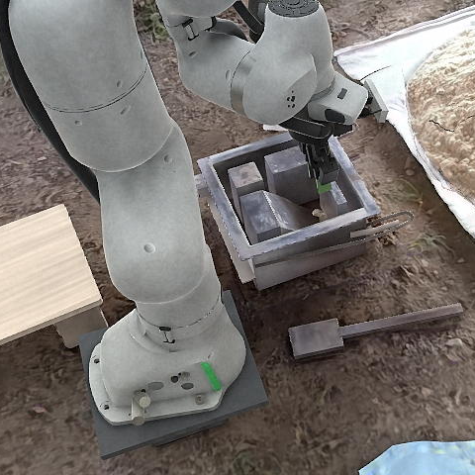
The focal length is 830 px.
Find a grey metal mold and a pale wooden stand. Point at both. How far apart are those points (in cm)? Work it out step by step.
Grey metal mold: at (283, 231), depth ≈ 137.7 cm
Pale wooden stand: at (25, 269), depth ≈ 130.1 cm
Offset in the image plane ≈ 40.2 cm
Depth offset = 137.7 - 130.1 = 7.6 cm
Distance = √(offset in the image plane² + depth offset²) = √(40.2² + 7.6²) = 40.9 cm
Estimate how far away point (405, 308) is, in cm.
138.9
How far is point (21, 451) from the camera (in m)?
1.256
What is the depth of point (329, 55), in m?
1.156
